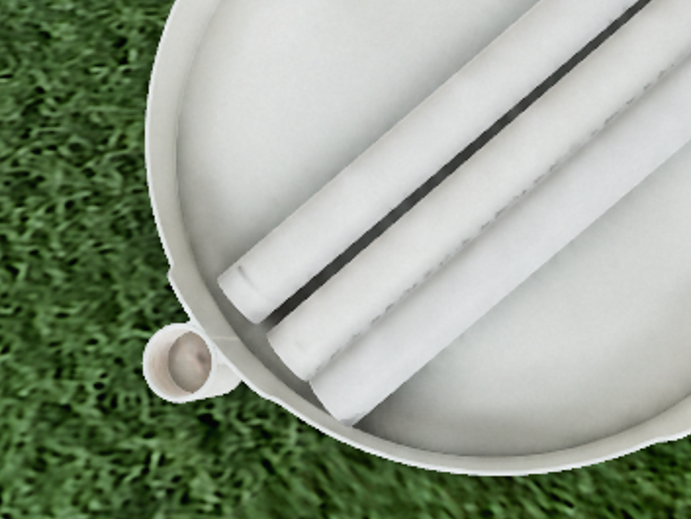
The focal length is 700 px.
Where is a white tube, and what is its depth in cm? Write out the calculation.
Position in the image: (308, 247)
Endpoints: (450, 78), (490, 125)
Span in the image = √((490 - 450)² + (125 - 78)²) = 62 px
Real span ≈ 2.8 cm
Distance = focal length · real span / span in the image = 700 · 2.8 / 62 = 31.6 cm
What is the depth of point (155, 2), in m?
0.385
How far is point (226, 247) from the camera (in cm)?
36.0
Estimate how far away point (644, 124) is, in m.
0.303
